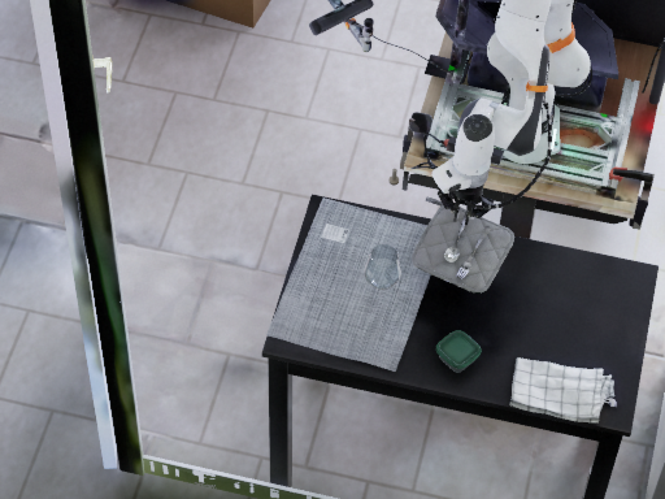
Using depth, how far is the grey pot holder located at (427,248) from the spot at pixel (456,356), in feet?
=> ~0.9 feet.
how far away is the grey pot holder located at (427,248) from the camera in this shot
(in feet)
=> ~14.4 feet.
What's the camera's distance to the clear stemless glass located at (388,269), in feet?
=> ~14.4 feet.
